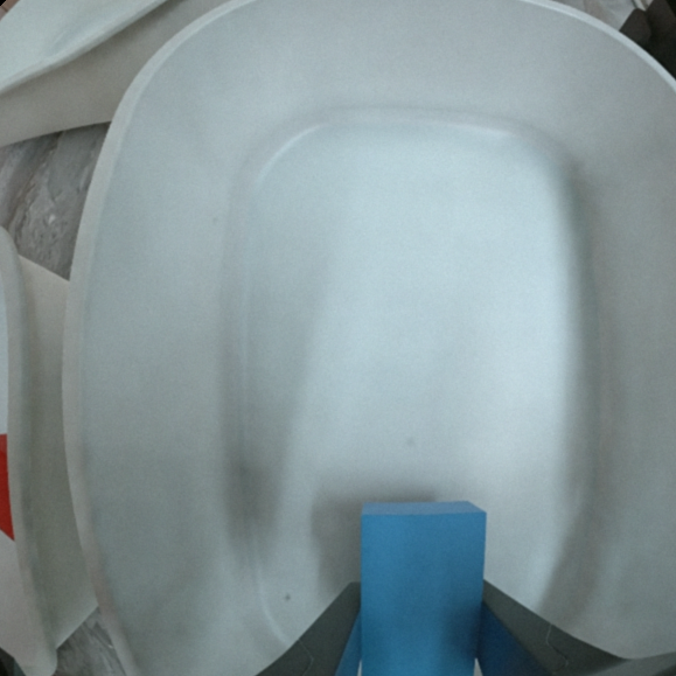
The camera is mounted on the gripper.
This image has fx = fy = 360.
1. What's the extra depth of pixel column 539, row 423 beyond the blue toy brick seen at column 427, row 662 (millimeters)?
44 millimeters
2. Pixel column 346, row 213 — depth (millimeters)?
125 millimeters
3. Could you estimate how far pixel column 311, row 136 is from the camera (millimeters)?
129 millimeters
